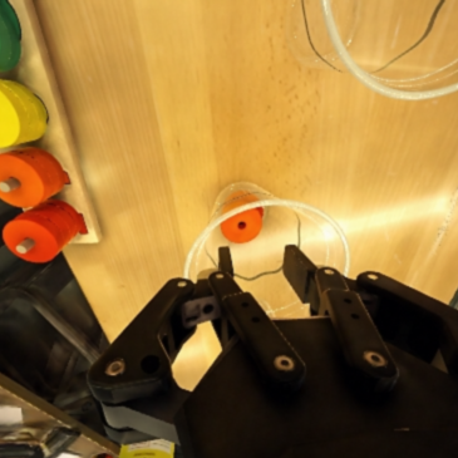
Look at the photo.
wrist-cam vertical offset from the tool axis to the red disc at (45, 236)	Up by 1 centimetre
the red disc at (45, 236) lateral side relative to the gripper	Left
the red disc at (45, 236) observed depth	17 centimetres
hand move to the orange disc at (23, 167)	Left by 15 centimetres, up by 6 centimetres and forward by 3 centimetres
